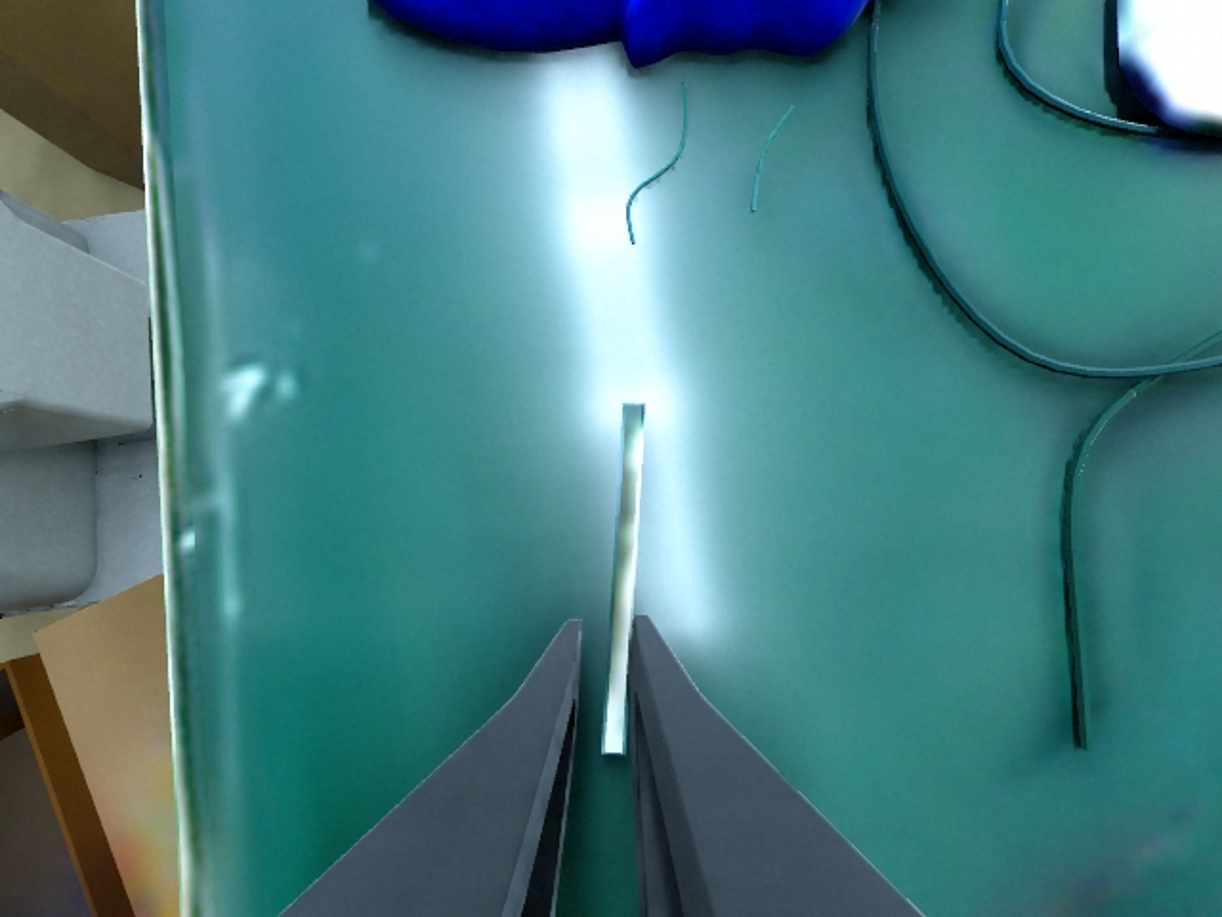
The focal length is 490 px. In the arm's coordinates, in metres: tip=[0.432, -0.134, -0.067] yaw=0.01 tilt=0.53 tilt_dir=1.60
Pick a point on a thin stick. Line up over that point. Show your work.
Thin stick: pixel (621, 568)
Spot straight below the gripper: (606, 635)
Offset right in the picture ≈ 0.002 m
Offset up in the picture ≈ 0.016 m
Picture right, in the arm's axes = (cos(yaw), sin(yaw)) = (cos(0.01), sin(0.01)) = (1.000, 0.010)
Picture up, in the arm's axes = (-sin(yaw), cos(yaw)) = (-0.010, 1.000)
Move = offset right × picture right + offset up × picture up = 0.002 × (1.000, 0.010) + 0.016 × (-0.010, 1.000) = (0.002, 0.016) m
Target = tip + move = (0.432, -0.134) + (0.002, 0.016) = (0.434, -0.118) m
Distance to move = √(0.002² + 0.016²) = 0.016 m
Lined up before the move (within 0.02 m)? 0.016 < 0.02, so yes
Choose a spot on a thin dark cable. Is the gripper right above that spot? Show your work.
Thin dark cable: pixel (1173, 367)
Spot straight below the gripper: (606, 635)
Offset right in the picture ≈ 0.130 m
Offset up in the picture ≈ 0.067 m
Picture right, in the arm's axes = (cos(yaw), sin(yaw)) = (cos(0.01), sin(0.01)) = (1.000, 0.010)
Picture up, in the arm's axes = (-sin(yaw), cos(yaw)) = (-0.010, 1.000)
Move = offset right × picture right + offset up × picture up = 0.130 × (1.000, 0.010) + 0.067 × (-0.010, 1.000) = (0.129, 0.068) m
Target = tip + move = (0.432, -0.134) + (0.129, 0.068) = (0.561, -0.066) m
Distance to move = √(0.129² + 0.068²) = 0.146 m
Lined up (within 0.02 m)? 0.146 ≥ 0.02, so no
